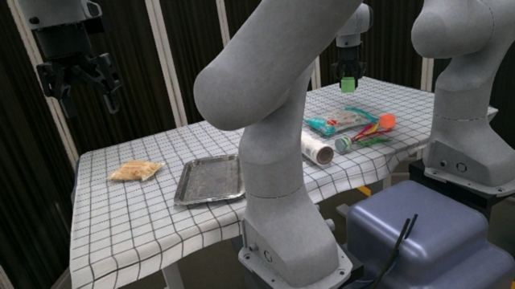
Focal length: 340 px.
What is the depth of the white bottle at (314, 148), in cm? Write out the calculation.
True span ≈ 5.8 cm
Edge pixels: (309, 158), (319, 140)
Span in pixels = sqrt((319 - 309)^2 + (158 - 140)^2) = 21 px
Depth = focal length * true span / span in pixels = 340 * 5.8 / 21 = 93.9 cm
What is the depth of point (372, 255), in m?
0.706
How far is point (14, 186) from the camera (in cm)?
133.8
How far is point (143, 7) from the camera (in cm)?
154.5
